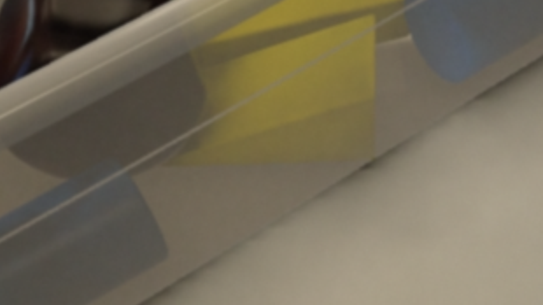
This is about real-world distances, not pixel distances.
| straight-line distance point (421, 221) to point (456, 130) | 3 centimetres |
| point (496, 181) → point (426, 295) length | 4 centimetres |
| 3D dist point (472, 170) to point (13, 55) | 12 centimetres |
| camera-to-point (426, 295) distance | 29 centimetres |
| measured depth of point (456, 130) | 32 centimetres |
